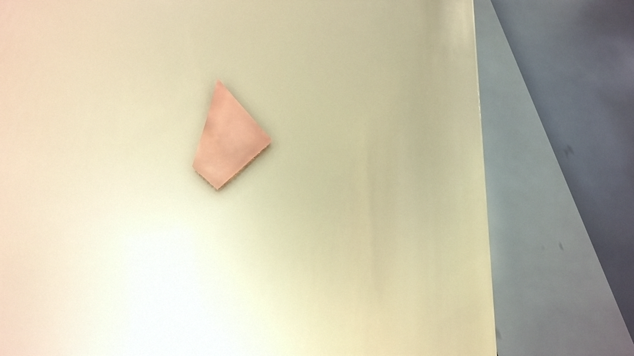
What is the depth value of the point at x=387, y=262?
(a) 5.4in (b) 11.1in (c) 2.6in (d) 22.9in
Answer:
a
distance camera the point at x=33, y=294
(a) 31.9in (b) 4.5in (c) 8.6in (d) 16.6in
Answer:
b
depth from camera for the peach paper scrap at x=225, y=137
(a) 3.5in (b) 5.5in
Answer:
b
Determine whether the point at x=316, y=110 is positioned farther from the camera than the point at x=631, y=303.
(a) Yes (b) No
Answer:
b
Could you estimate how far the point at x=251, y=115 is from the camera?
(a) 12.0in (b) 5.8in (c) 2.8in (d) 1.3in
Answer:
b
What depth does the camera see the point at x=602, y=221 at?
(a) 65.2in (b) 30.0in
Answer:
a
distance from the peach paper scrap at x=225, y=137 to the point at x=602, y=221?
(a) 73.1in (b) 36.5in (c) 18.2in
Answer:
a
